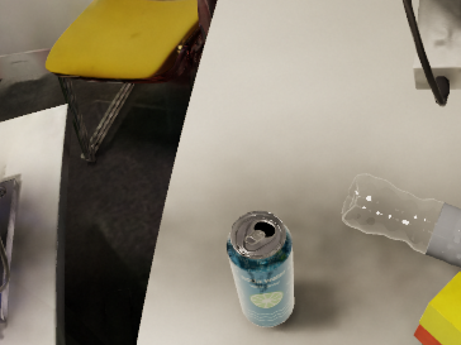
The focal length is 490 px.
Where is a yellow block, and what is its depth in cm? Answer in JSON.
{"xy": [457, 312], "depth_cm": 42.8}
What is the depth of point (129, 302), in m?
1.397
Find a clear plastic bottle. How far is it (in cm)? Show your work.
Location: (448, 225)
Endpoints: (415, 250), (434, 199)
Apparent size = sqrt((434 - 415)^2 + (250 - 199)^2) = 54 px
Actual size ≈ 6.9 cm
Distance = focal length * actual size / apparent size = 490 * 6.9 / 54 = 62.6 cm
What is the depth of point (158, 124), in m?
1.845
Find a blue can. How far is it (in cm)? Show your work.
Location: (272, 276)
Endpoints: (231, 270), (292, 267)
Apparent size = sqrt((292 - 231)^2 + (270 - 267)^2) = 61 px
Actual size ≈ 6.1 cm
Distance = focal length * actual size / apparent size = 490 * 6.1 / 61 = 49.0 cm
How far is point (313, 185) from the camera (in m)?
0.708
